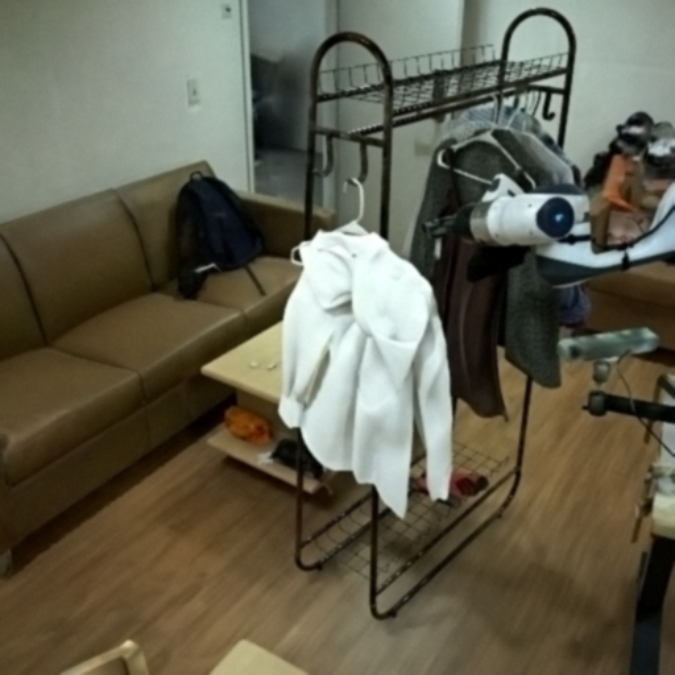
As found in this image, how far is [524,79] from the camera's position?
1.942 meters

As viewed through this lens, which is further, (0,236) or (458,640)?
(0,236)

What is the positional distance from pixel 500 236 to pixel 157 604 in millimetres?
1647

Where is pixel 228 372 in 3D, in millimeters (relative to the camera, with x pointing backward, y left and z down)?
(-2705, 384, 123)

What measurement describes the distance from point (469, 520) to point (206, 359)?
1.167 metres

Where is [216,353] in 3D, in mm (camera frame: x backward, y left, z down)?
(-3048, 480, 66)

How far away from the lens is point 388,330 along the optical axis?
5.531 feet

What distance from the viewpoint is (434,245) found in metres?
2.451

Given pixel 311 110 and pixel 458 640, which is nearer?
pixel 311 110

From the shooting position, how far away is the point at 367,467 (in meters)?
1.924

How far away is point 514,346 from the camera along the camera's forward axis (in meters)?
2.203

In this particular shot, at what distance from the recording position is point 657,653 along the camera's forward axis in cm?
209.5

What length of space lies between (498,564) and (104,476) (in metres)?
1.386

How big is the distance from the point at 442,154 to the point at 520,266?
0.435 meters

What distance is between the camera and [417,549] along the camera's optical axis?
2581 mm

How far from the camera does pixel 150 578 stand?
96.69 inches

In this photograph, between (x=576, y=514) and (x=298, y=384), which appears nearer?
(x=298, y=384)

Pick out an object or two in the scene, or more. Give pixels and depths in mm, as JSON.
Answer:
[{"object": "clothes rack", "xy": [352, 136], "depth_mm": 1643}, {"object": "backpack", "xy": [220, 223], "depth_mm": 3428}, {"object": "white shirt", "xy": [398, 307], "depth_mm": 1655}]
